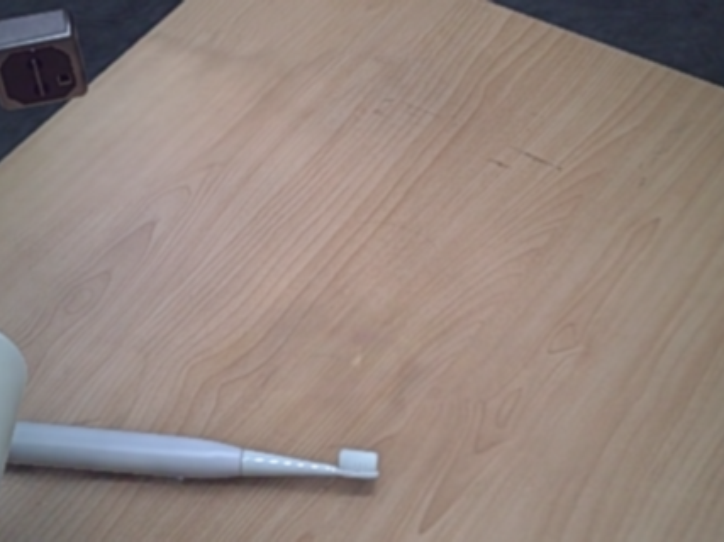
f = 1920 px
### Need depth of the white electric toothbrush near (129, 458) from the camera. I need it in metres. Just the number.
1.11

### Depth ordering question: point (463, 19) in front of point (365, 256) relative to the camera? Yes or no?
No

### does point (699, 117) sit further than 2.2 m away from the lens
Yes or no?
No

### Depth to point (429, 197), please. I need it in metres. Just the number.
1.31

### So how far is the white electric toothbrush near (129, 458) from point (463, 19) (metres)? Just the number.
0.51

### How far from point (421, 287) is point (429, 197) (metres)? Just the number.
0.09

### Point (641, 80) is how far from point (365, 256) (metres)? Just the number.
0.28

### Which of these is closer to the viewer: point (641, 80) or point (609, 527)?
point (609, 527)

